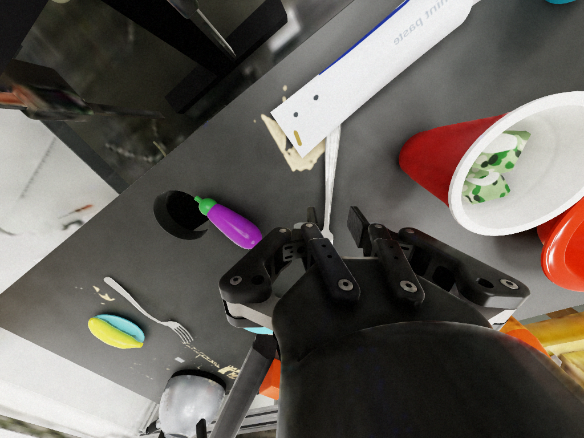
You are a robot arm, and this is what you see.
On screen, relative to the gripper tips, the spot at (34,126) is higher.
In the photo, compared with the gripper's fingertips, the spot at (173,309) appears lower.
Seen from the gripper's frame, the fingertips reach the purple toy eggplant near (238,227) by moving 100mm to the left, 28mm down and 22mm forward.
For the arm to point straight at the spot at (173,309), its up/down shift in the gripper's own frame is 218mm down.
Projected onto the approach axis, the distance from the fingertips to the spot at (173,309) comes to 51mm.
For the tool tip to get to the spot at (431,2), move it 54mm to the right, 147mm up and 17mm forward.
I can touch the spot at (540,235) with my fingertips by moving 250mm to the right, 36mm down and 29mm forward.
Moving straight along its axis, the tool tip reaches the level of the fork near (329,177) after 42mm.
